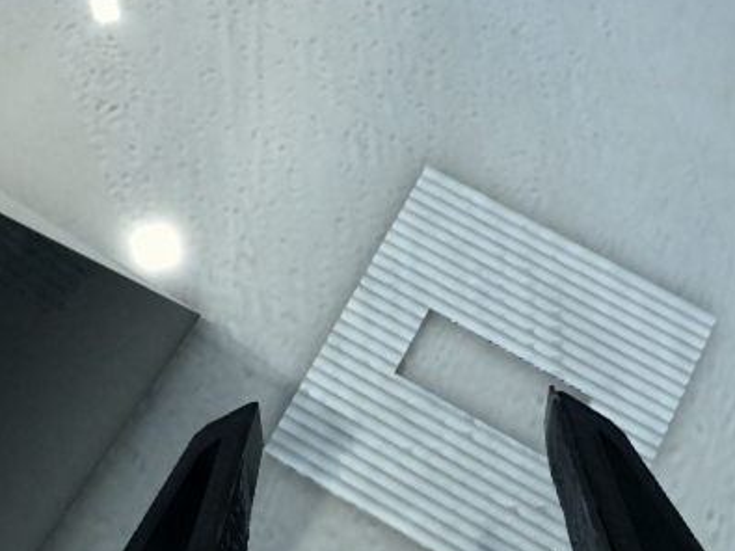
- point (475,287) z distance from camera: 241 mm.
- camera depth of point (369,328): 238 mm.
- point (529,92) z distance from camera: 261 mm.
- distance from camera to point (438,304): 239 mm.
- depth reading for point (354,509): 229 mm.
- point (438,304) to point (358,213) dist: 48 mm.
